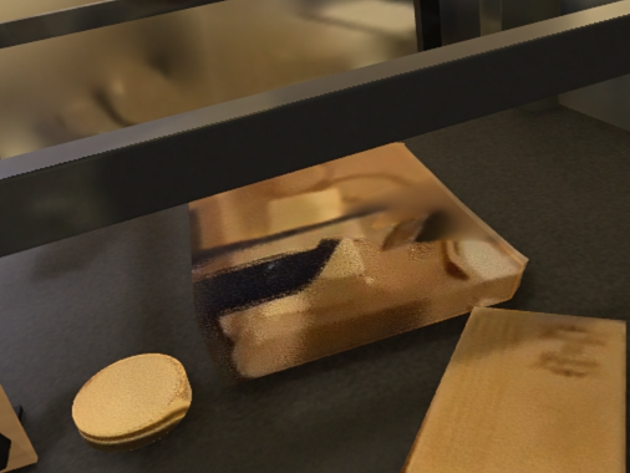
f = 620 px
Question: Under 41 centimeters from the camera, the round tan disc seen at (128, 418)? Yes or no?
Answer: Yes

Question: Depth to the surface at (218, 218), please. No need to be exact. Reply in plain English.
Answer: The depth is 49 centimeters.

Question: Which sits in front relative to the camera, the surface at (422, 263) or the surface at (616, 364)? Reply in plain English.
Answer: the surface at (616, 364)

Question: What is the distance between the camera and the surface at (509, 334)? No need to be exact. Reply in plain English.
Answer: The depth is 30 centimeters.

